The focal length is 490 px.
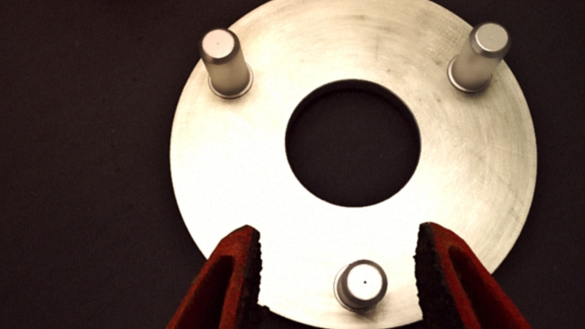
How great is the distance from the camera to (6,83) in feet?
0.68

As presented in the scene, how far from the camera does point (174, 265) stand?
0.595 ft

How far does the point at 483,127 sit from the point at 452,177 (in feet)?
0.08

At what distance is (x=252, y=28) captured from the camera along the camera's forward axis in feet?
0.66

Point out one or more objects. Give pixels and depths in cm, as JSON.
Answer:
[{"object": "silver plate", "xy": [220, 116], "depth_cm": 18.9}]

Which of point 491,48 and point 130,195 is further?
point 130,195

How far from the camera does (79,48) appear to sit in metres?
0.21

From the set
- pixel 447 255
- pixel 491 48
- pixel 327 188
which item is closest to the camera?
pixel 447 255

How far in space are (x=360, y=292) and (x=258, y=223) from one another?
0.05 m

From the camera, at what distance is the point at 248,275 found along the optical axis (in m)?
0.09

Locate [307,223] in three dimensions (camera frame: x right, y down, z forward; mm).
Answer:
(6, 21, 175)

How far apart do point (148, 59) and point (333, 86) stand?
0.253 ft

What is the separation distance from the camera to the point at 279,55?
196 mm

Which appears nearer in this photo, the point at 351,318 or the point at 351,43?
the point at 351,318

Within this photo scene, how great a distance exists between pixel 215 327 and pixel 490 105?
13.8cm

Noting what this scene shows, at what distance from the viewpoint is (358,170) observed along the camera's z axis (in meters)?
0.19

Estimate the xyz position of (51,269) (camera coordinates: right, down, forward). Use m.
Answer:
(-0.088, 0.039, 0.183)

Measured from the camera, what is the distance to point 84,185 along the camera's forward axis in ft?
0.63
